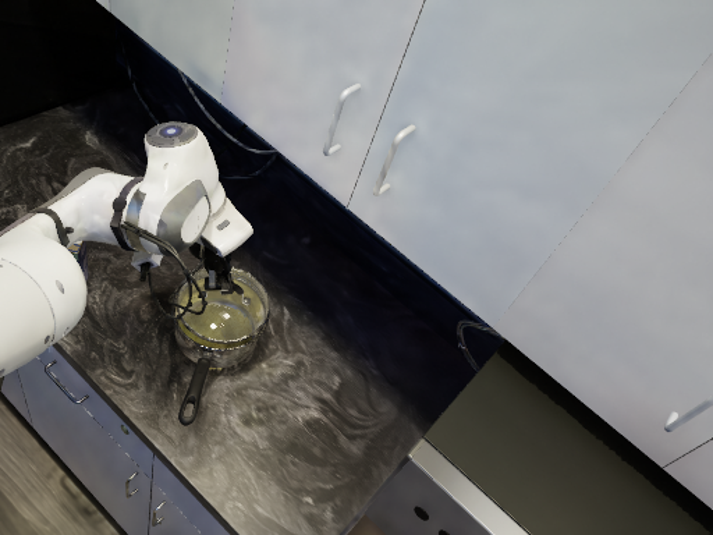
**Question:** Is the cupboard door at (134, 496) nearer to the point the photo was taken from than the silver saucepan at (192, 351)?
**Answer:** no

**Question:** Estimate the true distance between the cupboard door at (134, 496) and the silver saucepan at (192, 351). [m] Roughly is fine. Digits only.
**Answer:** 0.5

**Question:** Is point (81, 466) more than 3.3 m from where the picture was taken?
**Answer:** no

